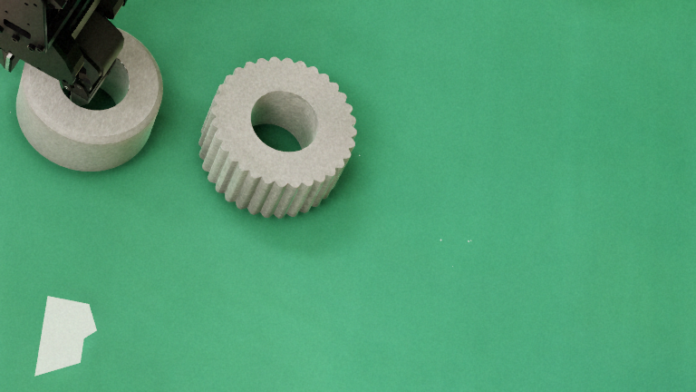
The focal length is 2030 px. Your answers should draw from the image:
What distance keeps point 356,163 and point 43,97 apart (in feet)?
0.81

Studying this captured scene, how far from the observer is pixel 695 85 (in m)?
1.64

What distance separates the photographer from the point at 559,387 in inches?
58.38

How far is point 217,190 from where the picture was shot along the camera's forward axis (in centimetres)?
148.2

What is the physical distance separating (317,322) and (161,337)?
11.4 centimetres

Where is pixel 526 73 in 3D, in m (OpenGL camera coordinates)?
(0.141, 0.097, -1.603)

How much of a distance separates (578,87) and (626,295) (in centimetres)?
18.0

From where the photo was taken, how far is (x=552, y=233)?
154.1 cm

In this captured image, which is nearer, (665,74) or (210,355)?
(210,355)

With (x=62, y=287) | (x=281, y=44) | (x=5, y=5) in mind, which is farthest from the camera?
(x=281, y=44)

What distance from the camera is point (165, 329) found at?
4.674ft

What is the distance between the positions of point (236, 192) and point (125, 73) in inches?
4.62

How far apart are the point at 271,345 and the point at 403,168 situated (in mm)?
185

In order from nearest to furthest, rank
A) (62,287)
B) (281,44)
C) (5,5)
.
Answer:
(5,5) → (62,287) → (281,44)

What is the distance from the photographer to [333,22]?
5.177 feet

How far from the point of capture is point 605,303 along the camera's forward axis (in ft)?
5.00

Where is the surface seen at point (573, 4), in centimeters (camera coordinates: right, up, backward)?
(18.2, 15.5, -164.5)

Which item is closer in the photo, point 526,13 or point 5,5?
point 5,5

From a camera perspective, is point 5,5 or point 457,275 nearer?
point 5,5

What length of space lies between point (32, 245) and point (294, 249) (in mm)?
190

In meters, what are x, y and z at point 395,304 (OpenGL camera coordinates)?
(0.035, -0.079, -1.480)

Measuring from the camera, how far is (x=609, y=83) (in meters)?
1.62

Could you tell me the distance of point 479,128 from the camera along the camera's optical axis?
1568 millimetres
